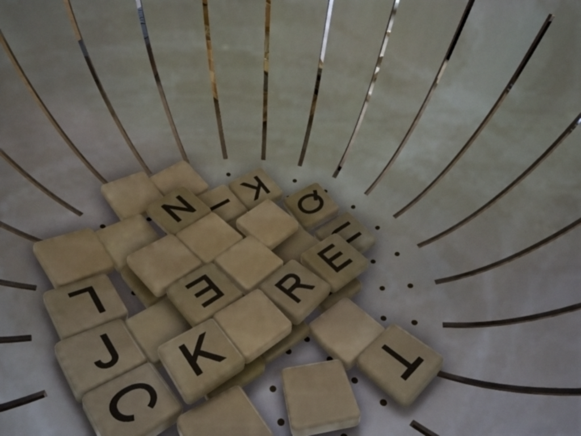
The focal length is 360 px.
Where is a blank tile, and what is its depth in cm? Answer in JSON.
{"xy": [328, 385], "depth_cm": 10.1}
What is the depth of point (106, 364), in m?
0.10
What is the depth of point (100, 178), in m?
0.18
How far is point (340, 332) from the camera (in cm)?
11.5
